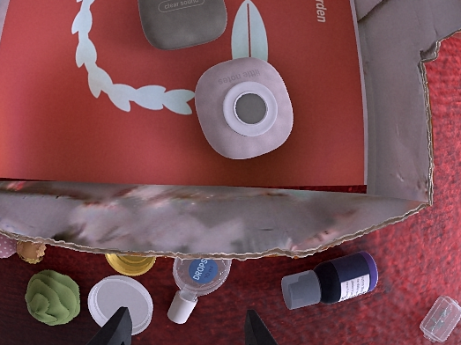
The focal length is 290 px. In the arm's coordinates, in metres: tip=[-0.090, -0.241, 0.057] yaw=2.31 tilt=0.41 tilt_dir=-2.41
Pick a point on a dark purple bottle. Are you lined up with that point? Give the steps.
Dark purple bottle: at (333, 288)
Where the gripper would land: (191, 278)
Gap right in the image ≈ 0.081 m
Gap up in the image ≈ -0.006 m
Image right, in the arm's axes = (cos(yaw), sin(yaw)) = (cos(2.31), sin(2.31)) = (-0.674, 0.739)
Image up, in the arm's axes = (-sin(yaw), cos(yaw)) = (-0.739, -0.674)
Move = gap right × image right + gap up × image up = 0.081 × (-0.674, 0.739) + (-0.006) × (-0.739, -0.674) = (-0.050, 0.064) m
Target = tip + move = (-0.090, -0.241) + (-0.050, 0.064) = (-0.140, -0.177) m
Length of the move = √((-0.050)² + 0.064²) = 0.081 m
Lined up (within 0.02 m)? 0.081 ≥ 0.02, so no
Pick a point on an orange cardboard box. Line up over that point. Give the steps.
Orange cardboard box: at (423, 12)
Where the gripper would land: (191, 278)
Gap right in the image ≈ 0.118 m
Gap up in the image ≈ 0.141 m
Image right, in the arm's axes = (cos(yaw), sin(yaw)) = (cos(2.31), sin(2.31)) = (-0.674, 0.739)
Image up, in the arm's axes = (-sin(yaw), cos(yaw)) = (-0.739, -0.674)
Move = gap right × image right + gap up × image up = 0.118 × (-0.674, 0.739) + 0.141 × (-0.739, -0.674) = (-0.184, -0.008) m
Target = tip + move = (-0.090, -0.241) + (-0.184, -0.008) = (-0.274, -0.249) m
Length of the move = √((-0.184)² + (-0.008)²) = 0.184 m
Lined up already (within 0.02 m)? 0.184 ≥ 0.02, so no
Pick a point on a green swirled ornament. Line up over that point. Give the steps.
Green swirled ornament: at (58, 294)
Where the gripper would land: (191, 278)
Gap right in the image ≈ -0.083 m
Gap up in the image ≈ -0.015 m
Image right, in the arm's axes = (cos(yaw), sin(yaw)) = (cos(2.31), sin(2.31)) = (-0.674, 0.739)
Image up, in the arm's axes = (-sin(yaw), cos(yaw)) = (-0.739, -0.674)
Move = gap right × image right + gap up × image up = -0.083 × (-0.674, 0.739) + (-0.015) × (-0.739, -0.674) = (0.067, -0.051) m
Target = tip + move = (-0.090, -0.241) + (0.067, -0.051) = (-0.023, -0.292) m
Length of the move = √(0.067² + (-0.051)²) = 0.084 m
Lined up already (within 0.02 m)? 0.084 ≥ 0.02, so no
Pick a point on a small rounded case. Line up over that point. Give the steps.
Small rounded case: at (197, 9)
Where the gripper would land: (191, 278)
Gap right in the image ≈ 0.003 m
Gap up in the image ≈ 0.150 m
Image right, in the arm's axes = (cos(yaw), sin(yaw)) = (cos(2.31), sin(2.31)) = (-0.674, 0.739)
Image up, in the arm's axes = (-sin(yaw), cos(yaw)) = (-0.739, -0.674)
Move = gap right × image right + gap up × image up = 0.003 × (-0.674, 0.739) + 0.150 × (-0.739, -0.674) = (-0.113, -0.099) m
Target = tip + move = (-0.090, -0.241) + (-0.113, -0.099) = (-0.203, -0.340) m
Length of the move = √((-0.113)² + (-0.099)²) = 0.150 m
Lined up already (within 0.02 m)? 0.150 ≥ 0.02, so no
